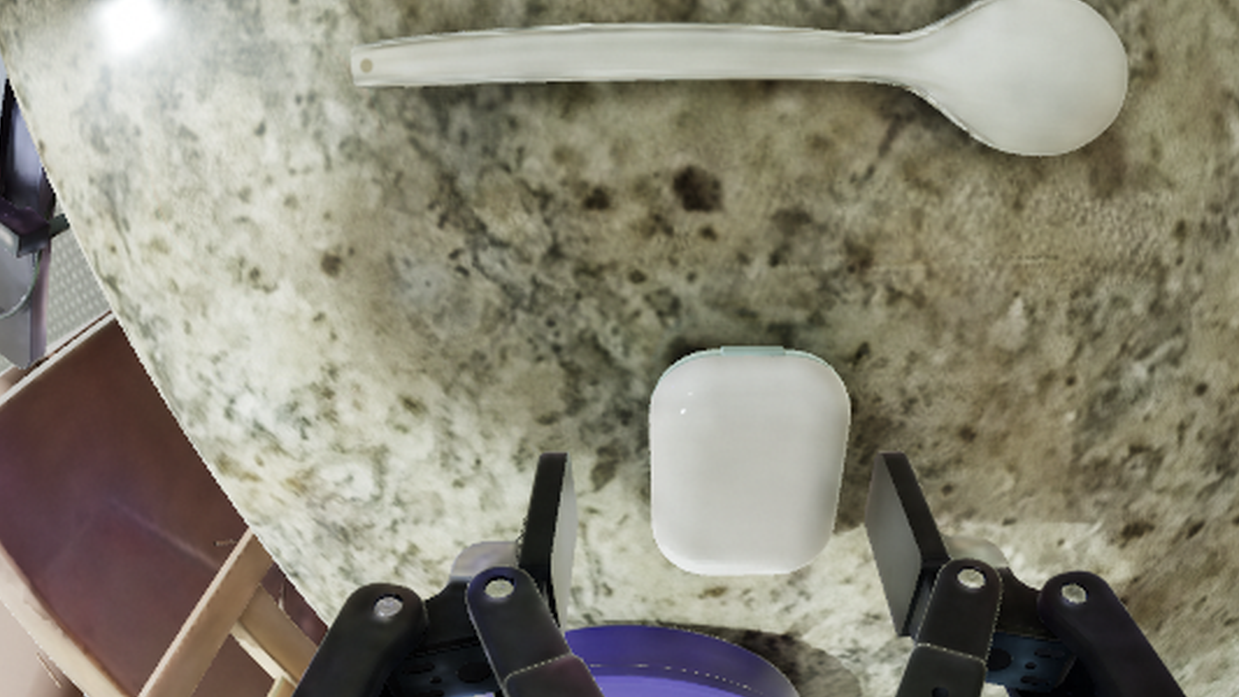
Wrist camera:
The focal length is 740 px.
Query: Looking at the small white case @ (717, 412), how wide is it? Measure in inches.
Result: 1.7 inches
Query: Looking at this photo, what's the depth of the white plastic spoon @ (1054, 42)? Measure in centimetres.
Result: 12.5 centimetres
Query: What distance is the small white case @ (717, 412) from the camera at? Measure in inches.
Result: 6.0 inches
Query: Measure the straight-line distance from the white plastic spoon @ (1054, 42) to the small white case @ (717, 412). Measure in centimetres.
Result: 10.2 centimetres
